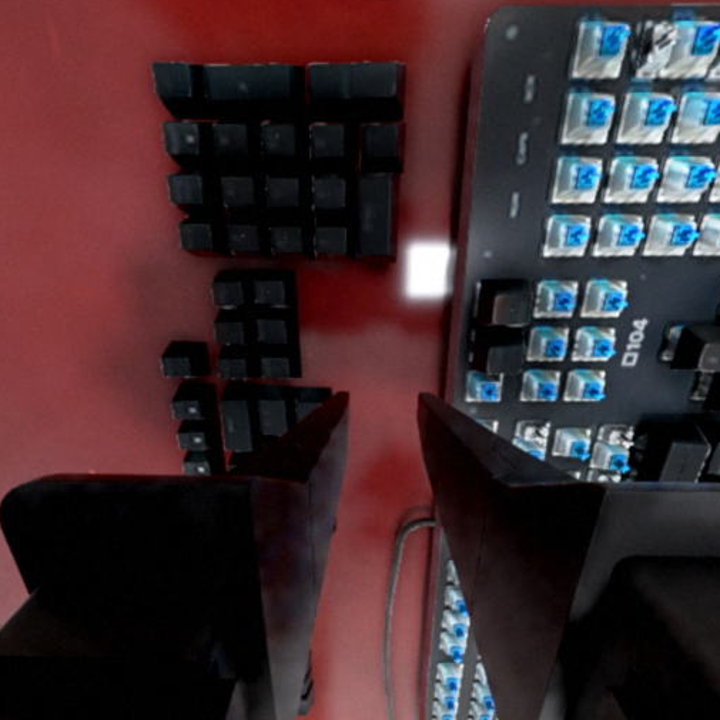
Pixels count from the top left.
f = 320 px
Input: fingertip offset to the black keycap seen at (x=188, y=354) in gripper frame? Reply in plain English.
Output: 91 mm to the left, 2 mm up and 44 mm forward in the hand's frame.
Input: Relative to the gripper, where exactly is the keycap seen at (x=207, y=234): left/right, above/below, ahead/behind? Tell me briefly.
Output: 73 mm to the left, 57 mm up and 41 mm forward.
